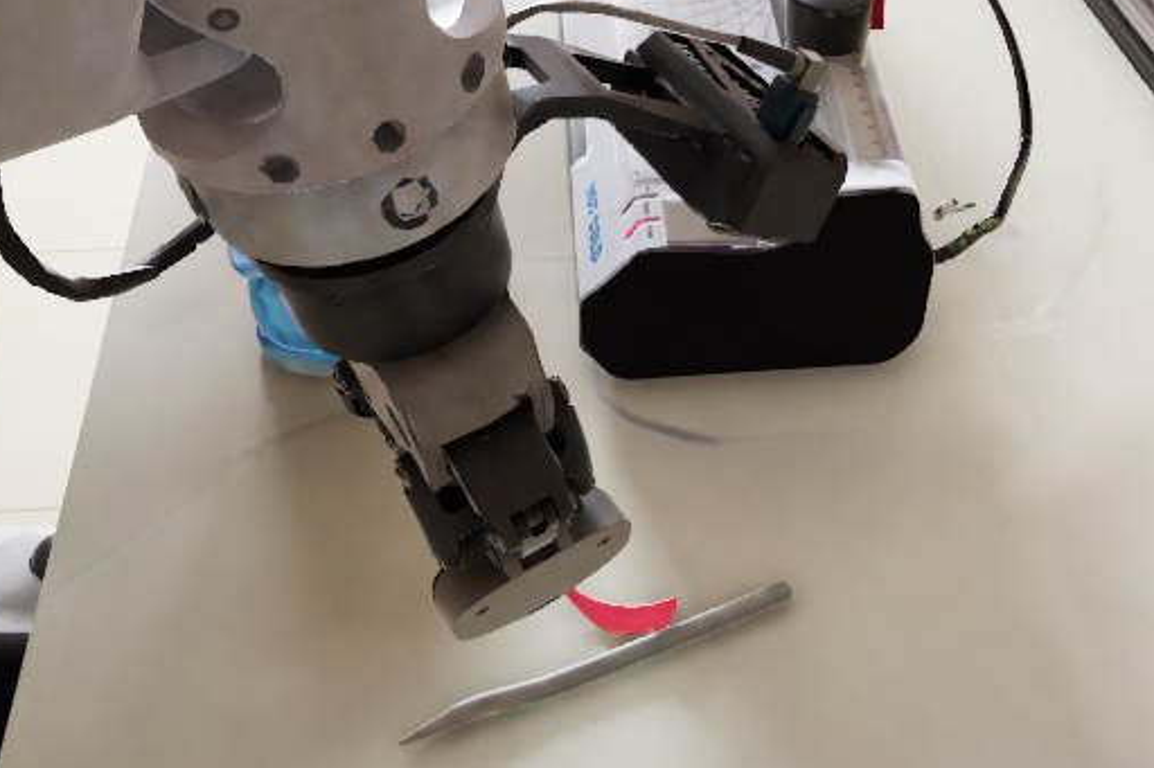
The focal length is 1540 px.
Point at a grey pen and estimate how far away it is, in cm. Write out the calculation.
Location: (539, 685)
Edges: (401, 738), (791, 592)
Span in the image = √((791 − 401)² + (738 − 592)²) = 416 px
Real span ≈ 14.7 cm
Depth = focal length × real span ÷ span in the image = 1540 × 14.7 ÷ 416 = 54.4 cm
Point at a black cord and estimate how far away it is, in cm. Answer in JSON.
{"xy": [1013, 176], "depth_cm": 64.8}
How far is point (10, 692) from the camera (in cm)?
111.2
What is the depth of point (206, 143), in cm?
30.9
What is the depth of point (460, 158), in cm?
32.5
